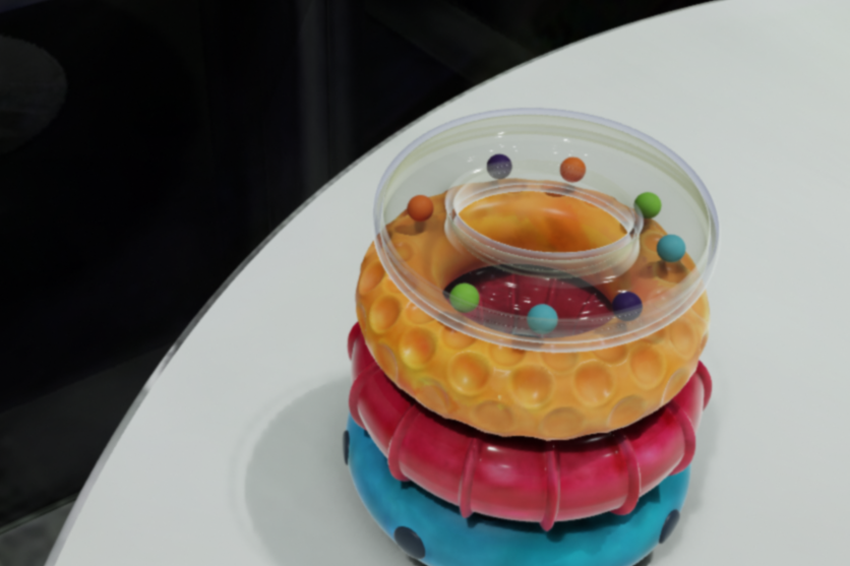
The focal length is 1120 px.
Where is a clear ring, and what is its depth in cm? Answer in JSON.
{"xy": [554, 151], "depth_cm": 28.8}
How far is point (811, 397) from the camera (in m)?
0.351
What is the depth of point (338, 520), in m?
0.317
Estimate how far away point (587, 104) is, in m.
0.493
